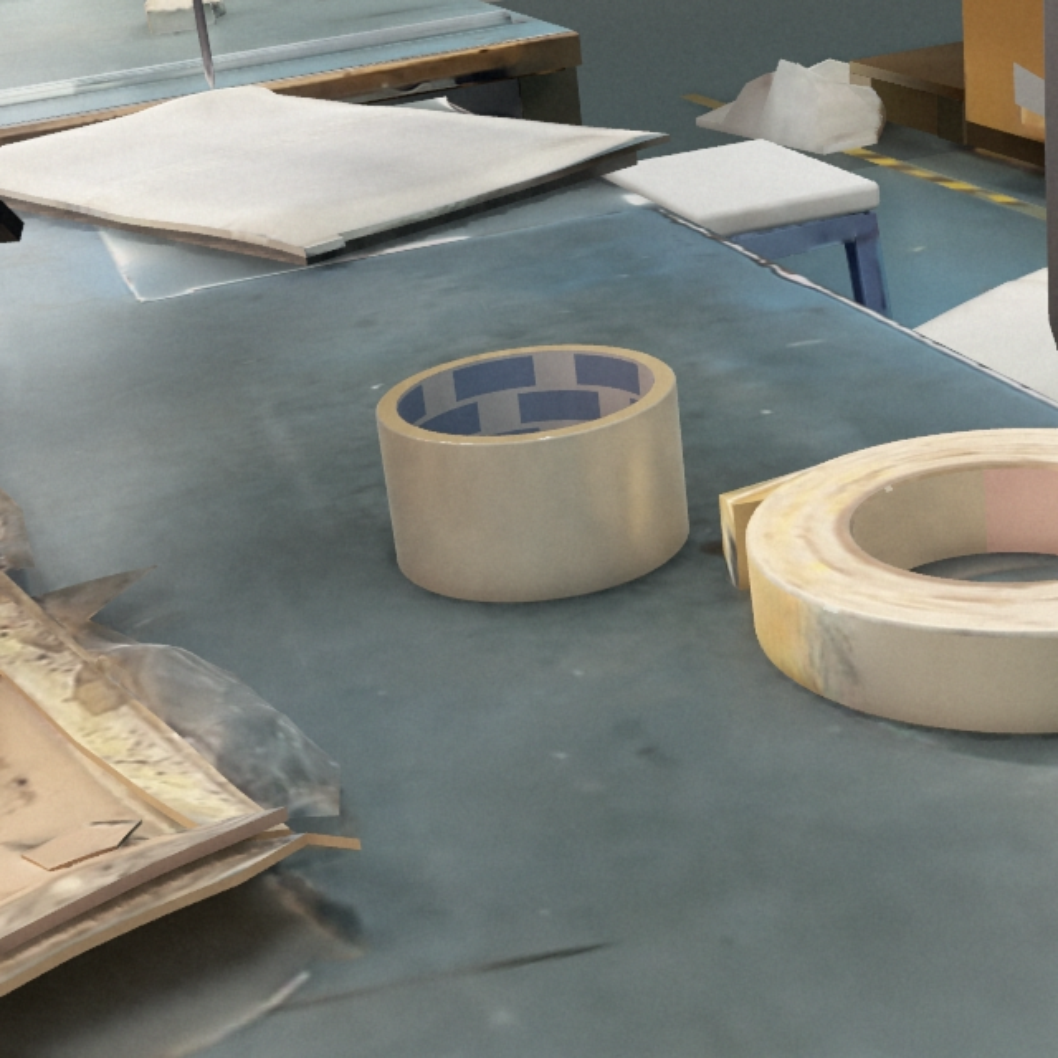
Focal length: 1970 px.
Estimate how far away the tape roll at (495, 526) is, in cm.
55.7
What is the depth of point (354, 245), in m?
0.943
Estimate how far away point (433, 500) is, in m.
0.541
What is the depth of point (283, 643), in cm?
53.7
